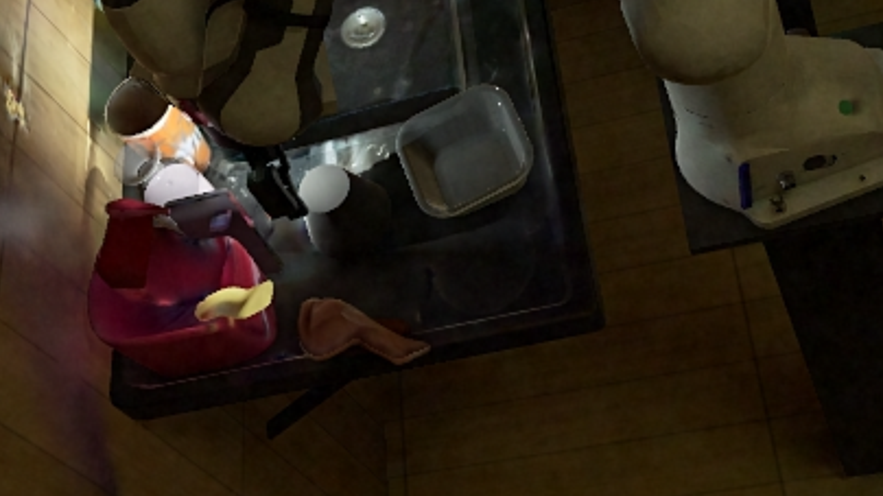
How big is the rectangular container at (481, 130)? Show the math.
Real span ≈ 12.9 cm
Edge pixels: (406, 178), (522, 126)
Span in pixels = √((522 - 406)² + (178 - 126)²) = 127 px
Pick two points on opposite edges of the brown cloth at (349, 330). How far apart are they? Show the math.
Real span ≈ 10.8 cm
Edge pixels: (297, 328), (407, 334)
Span in pixels = √((407 - 297)² + (334 - 328)²) = 110 px
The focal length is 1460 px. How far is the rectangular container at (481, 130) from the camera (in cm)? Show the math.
Depth = focal length · real span / span in pixels = 1460 · 12.9 / 127 = 148.3 cm
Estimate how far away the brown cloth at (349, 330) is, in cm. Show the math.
Depth = focal length · real span / span in pixels = 1460 · 10.8 / 110 = 143.3 cm
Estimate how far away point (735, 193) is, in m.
1.35
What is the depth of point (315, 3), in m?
1.06
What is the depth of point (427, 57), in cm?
176.7
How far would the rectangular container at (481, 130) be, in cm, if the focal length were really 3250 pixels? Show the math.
Depth = focal length · real span / span in pixels = 3250 · 12.9 / 127 = 330.1 cm
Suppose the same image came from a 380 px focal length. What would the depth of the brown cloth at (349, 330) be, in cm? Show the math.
Depth = focal length · real span / span in pixels = 380 · 10.8 / 110 = 37.3 cm
